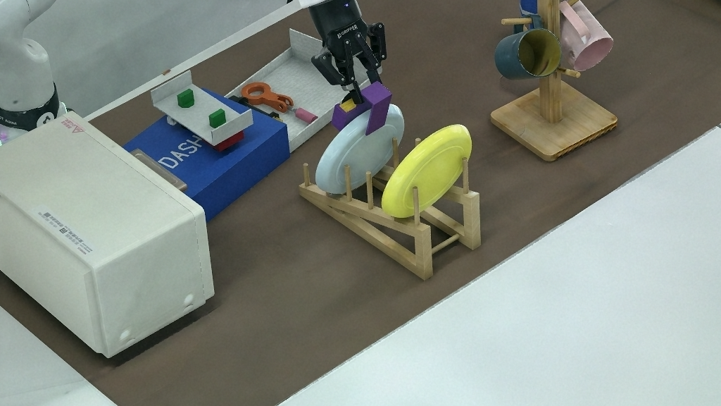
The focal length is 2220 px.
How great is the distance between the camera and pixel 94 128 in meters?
3.54

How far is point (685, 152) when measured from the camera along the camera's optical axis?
3.72 metres

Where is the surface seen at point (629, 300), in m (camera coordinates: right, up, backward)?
(0.418, -0.151, -3.439)

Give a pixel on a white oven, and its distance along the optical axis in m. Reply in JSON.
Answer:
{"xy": [108, 214], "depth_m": 3.360}

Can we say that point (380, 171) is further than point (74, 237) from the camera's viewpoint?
Yes

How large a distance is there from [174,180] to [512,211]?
571 millimetres

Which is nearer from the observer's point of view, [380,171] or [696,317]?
[696,317]

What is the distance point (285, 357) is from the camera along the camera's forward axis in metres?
3.39

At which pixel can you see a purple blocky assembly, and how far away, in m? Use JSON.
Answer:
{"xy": [374, 99], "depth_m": 3.471}

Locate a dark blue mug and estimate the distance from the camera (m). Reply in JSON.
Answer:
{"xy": [523, 60], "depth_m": 3.724}

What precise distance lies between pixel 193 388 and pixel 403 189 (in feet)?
1.45

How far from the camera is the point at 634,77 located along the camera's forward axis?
388.8 centimetres

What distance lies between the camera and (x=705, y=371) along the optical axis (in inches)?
130.04

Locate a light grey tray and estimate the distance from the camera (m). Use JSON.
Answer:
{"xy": [173, 88], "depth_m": 3.745}

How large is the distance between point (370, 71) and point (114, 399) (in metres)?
0.65

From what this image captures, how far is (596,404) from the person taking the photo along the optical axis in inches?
128.54

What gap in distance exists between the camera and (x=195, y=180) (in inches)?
143.06

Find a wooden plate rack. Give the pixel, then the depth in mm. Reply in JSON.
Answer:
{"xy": [469, 232], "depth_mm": 3537}

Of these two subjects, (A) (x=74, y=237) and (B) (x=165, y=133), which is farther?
(B) (x=165, y=133)

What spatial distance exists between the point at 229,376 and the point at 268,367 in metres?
0.06

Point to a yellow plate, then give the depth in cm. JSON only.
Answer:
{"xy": [436, 161], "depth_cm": 342.1}

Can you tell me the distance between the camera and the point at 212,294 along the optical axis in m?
3.46

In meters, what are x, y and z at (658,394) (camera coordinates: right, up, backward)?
(0.440, -0.282, -3.273)
